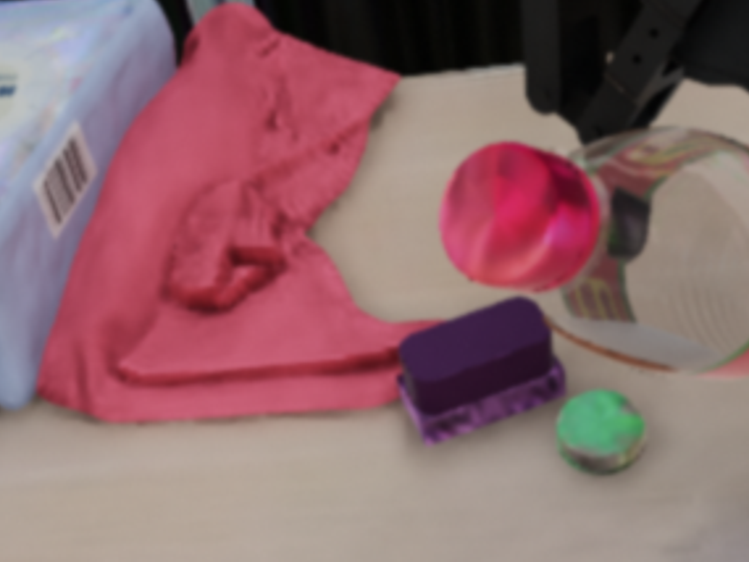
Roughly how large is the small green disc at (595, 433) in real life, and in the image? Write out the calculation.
Physical size ≈ 3.4 cm
Endpoints: (557, 438), (643, 427)
Size in pixels = √((643 - 557)² + (438 - 427)²) = 87 px
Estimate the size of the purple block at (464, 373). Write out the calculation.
Physical size ≈ 6.6 cm
Endpoints: (401, 396), (551, 342)
Size in pixels = √((551 - 401)² + (396 - 342)²) = 159 px
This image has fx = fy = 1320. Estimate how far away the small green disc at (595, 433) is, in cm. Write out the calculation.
Distance from the camera = focal length × physical size / size in pixels = 1320 × 3.4 / 87 = 51.6 cm
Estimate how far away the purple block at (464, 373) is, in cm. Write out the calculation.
Distance from the camera = focal length × physical size / size in pixels = 1320 × 6.6 / 159 = 54.8 cm
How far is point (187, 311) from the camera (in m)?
0.602
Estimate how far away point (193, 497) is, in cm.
54.1
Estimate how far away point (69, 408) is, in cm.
58.2
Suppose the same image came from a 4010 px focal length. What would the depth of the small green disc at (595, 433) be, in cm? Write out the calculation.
Distance from the camera = focal length × physical size / size in pixels = 4010 × 3.4 / 87 = 156.7 cm
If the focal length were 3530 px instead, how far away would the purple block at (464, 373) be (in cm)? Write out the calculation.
Distance from the camera = focal length × physical size / size in pixels = 3530 × 6.6 / 159 = 146.5 cm
